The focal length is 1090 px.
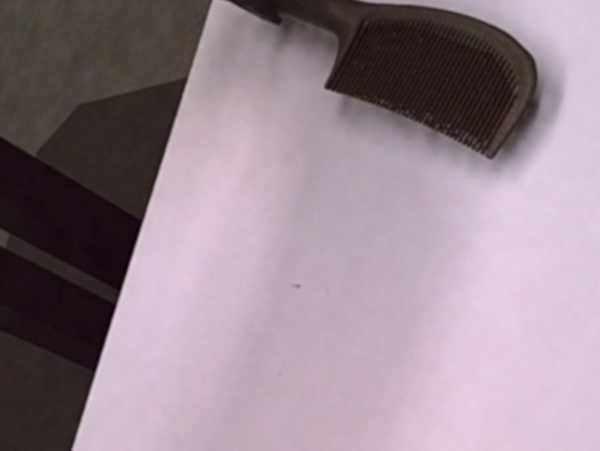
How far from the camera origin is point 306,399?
0.460 m

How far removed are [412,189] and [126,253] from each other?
67.1cm

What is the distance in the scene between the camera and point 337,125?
522 millimetres

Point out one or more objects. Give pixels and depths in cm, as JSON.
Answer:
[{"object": "dark brown comb", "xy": [455, 73], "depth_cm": 46.3}]

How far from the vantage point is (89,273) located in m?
1.160

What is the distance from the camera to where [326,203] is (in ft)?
1.653

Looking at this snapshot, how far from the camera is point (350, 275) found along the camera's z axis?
0.475 meters

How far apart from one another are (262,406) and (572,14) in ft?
0.702

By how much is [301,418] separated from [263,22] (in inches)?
9.29

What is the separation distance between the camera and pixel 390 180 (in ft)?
1.589

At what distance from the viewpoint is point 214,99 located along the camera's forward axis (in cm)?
59.0

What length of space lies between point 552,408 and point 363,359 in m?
0.091

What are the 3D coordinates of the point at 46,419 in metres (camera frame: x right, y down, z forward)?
(-0.278, 0.213, 1.193)

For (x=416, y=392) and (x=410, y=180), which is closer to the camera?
(x=416, y=392)

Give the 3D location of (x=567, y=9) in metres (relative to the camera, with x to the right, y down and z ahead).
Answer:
(0.114, -0.092, 0.463)

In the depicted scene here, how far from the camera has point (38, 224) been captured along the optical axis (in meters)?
1.052
